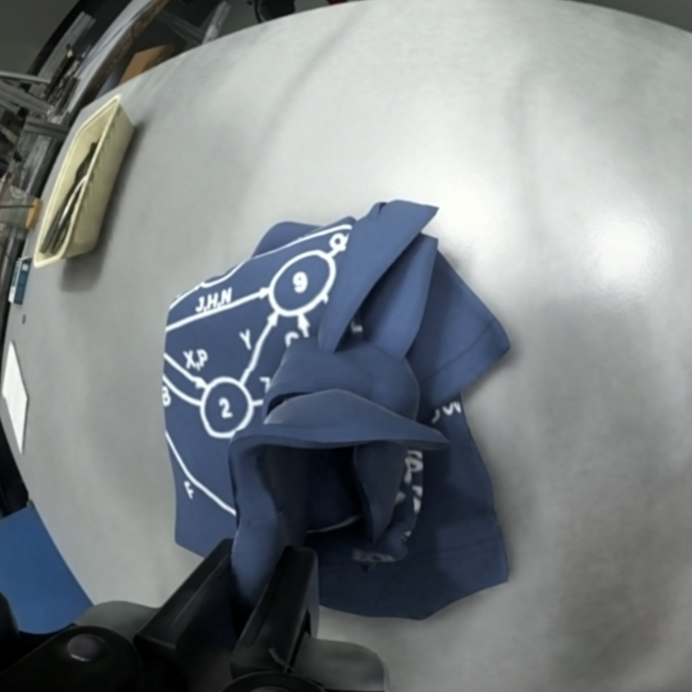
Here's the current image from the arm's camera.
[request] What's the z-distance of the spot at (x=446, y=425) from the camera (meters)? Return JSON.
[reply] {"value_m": 0.155}
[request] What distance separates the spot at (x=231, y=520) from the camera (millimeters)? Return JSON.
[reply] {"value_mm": 150}
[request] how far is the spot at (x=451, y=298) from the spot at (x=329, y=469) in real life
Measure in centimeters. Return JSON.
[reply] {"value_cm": 9.4}
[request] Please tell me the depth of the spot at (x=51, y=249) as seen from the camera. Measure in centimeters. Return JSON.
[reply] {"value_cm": 34.6}
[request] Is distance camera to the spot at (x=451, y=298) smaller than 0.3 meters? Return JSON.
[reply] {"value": true}
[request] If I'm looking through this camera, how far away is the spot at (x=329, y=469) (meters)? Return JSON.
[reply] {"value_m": 0.142}
